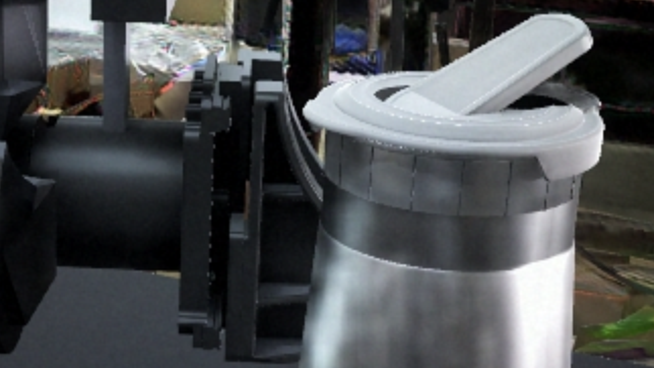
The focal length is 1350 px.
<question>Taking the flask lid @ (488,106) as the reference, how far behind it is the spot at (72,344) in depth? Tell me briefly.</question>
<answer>About 14.9 inches further away.</answer>
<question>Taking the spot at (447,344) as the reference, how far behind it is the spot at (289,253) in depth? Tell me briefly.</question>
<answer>About 3.7 inches further away.</answer>
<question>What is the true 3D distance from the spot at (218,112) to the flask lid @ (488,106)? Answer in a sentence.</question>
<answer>My estimate is 4.1 inches.</answer>
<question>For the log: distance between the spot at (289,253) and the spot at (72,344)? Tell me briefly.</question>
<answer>roughly 12.9 inches</answer>
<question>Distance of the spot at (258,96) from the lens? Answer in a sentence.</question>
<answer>That's 18.0 inches.</answer>
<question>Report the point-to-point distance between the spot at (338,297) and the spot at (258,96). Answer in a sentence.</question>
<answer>It's about 3.3 inches.</answer>
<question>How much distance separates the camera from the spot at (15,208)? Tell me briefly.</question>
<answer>Looks like 17.0 inches.</answer>
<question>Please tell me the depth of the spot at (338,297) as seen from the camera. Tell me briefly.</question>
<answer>About 16.1 inches.</answer>
